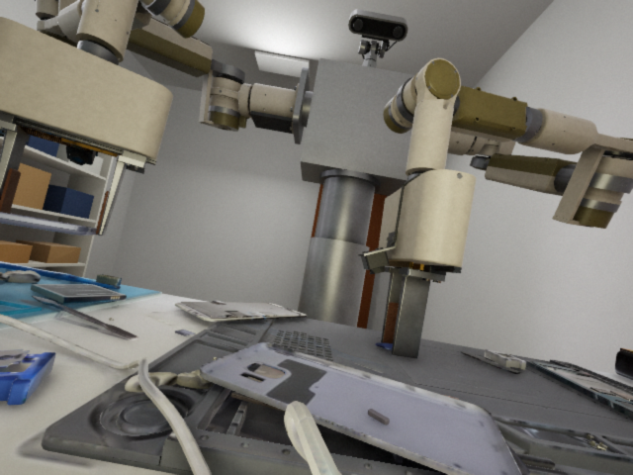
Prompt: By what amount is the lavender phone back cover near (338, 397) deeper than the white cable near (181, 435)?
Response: It's 0.049 m deeper.

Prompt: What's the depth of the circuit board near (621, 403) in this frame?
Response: 0.249 m, roughly.

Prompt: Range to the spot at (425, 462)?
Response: It's roughly 0.104 m from the lens.

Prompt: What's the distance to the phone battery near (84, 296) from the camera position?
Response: 0.273 m, roughly.

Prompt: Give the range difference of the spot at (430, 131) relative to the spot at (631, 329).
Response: Looks like -0.781 m.

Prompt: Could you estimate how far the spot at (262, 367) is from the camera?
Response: I'd say 0.172 m.

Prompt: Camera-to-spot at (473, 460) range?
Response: It's 0.113 m away.

